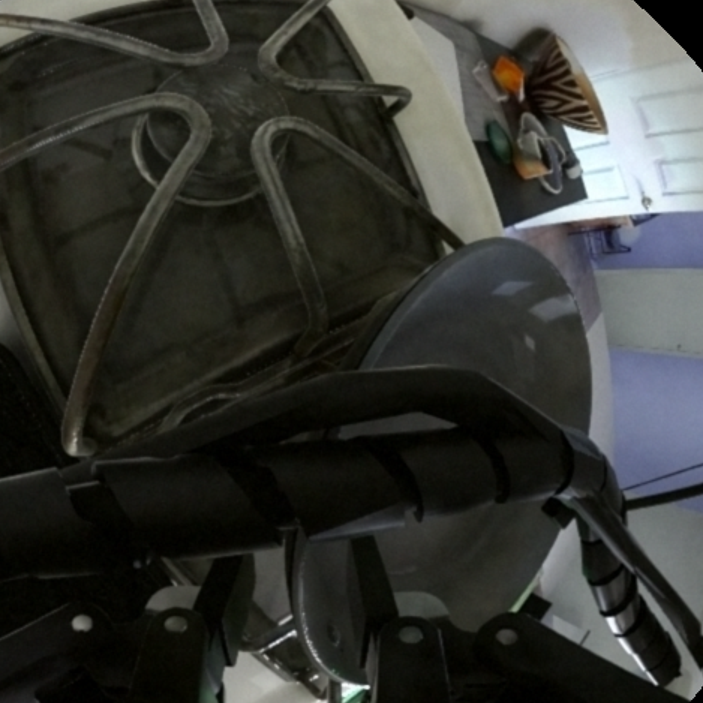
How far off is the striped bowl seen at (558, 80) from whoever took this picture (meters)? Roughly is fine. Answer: 0.54 m
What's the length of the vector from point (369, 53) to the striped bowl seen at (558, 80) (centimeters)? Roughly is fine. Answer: 77 cm
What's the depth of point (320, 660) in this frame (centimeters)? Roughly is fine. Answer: 7 cm
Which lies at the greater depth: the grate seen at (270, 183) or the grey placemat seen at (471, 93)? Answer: the grey placemat
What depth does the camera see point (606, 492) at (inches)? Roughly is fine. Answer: 2 in
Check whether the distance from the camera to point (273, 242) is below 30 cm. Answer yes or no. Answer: yes
